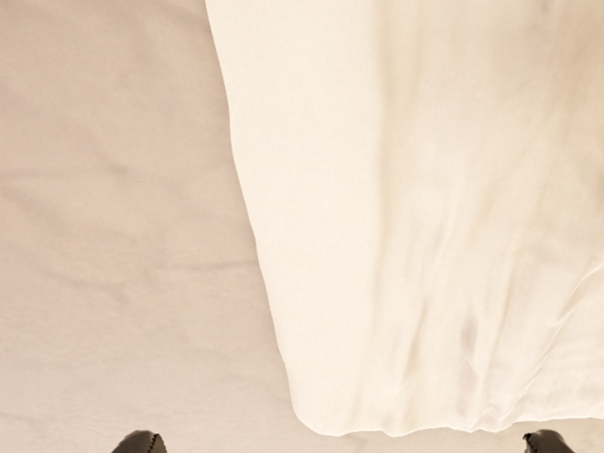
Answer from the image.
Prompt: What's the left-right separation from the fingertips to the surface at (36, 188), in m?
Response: Left 0.139 m.

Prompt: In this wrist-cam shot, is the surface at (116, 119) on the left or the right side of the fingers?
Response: Left.

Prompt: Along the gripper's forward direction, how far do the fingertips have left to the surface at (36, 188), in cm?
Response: 18.8 cm.

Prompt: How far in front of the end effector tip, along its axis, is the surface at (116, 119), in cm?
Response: 18.1 cm.

